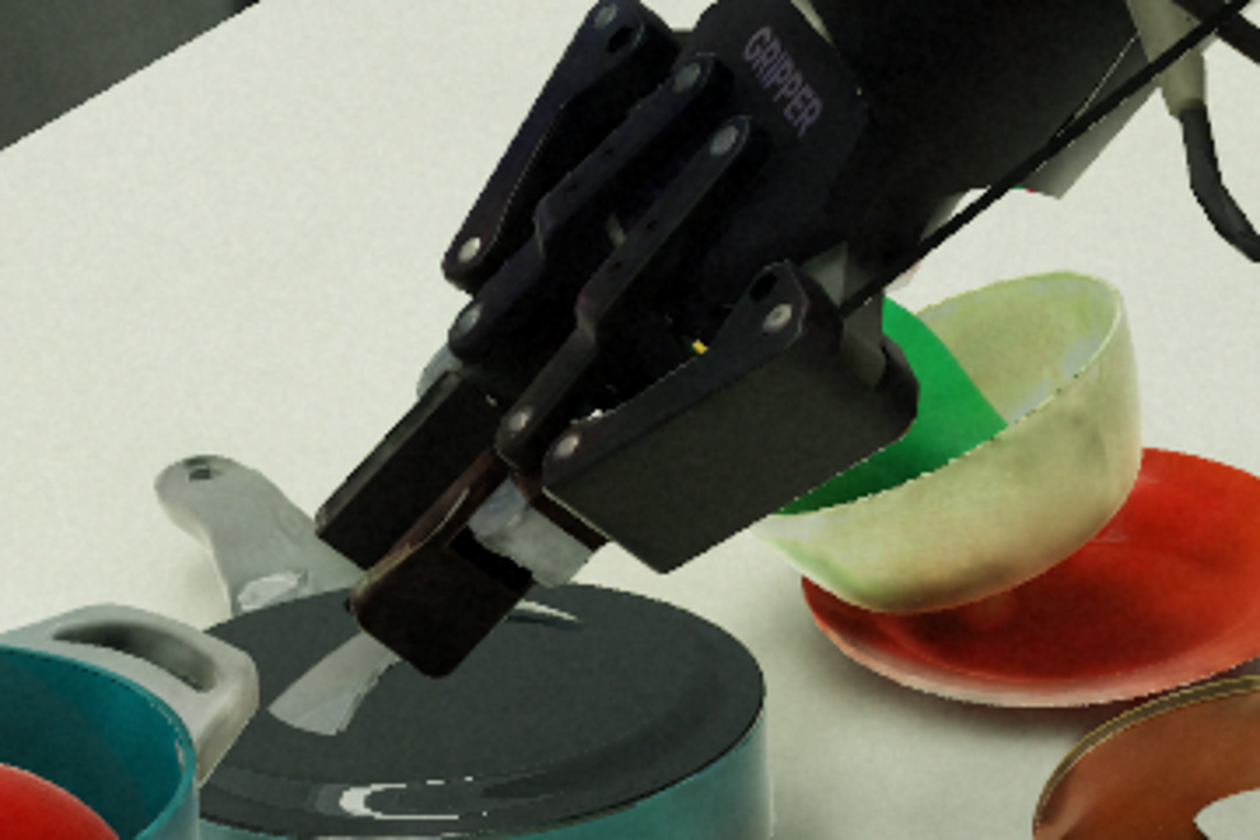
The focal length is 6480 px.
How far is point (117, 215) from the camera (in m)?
1.462
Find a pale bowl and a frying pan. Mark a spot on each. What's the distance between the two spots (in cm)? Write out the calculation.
Pale bowl: at (1072, 414), depth ≈ 115.1 cm
Frying pan: at (722, 810), depth ≈ 108.2 cm
Offset in the image plane ≈ 9.5 cm
Depth offset = 115.1 - 108.2 = 6.9 cm
Distance = sqrt(offset in the image plane^2 + depth offset^2) = sqrt(9.5^2 + 6.9^2) = 11.7 cm
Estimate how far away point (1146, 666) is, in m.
1.164
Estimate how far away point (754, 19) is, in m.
1.085
